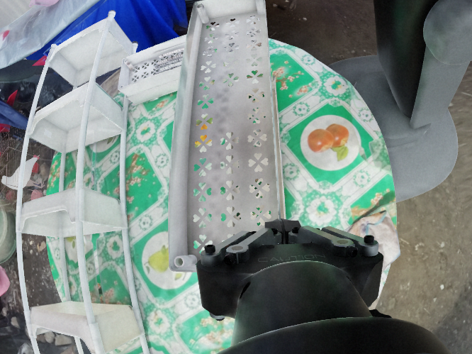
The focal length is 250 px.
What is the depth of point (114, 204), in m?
0.44
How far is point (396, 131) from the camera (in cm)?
65.8
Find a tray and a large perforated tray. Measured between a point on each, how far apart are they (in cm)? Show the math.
Tray: at (176, 42), depth ≈ 50.0 cm
Large perforated tray: at (180, 238), depth ≈ 22.3 cm
Offset in the image plane ≈ 38.4 cm
Depth offset = 50.0 - 22.3 = 27.7 cm
Total distance = √(offset in the image plane² + depth offset²) = √(38.4² + 27.7²) = 47.3 cm
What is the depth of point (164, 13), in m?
1.03
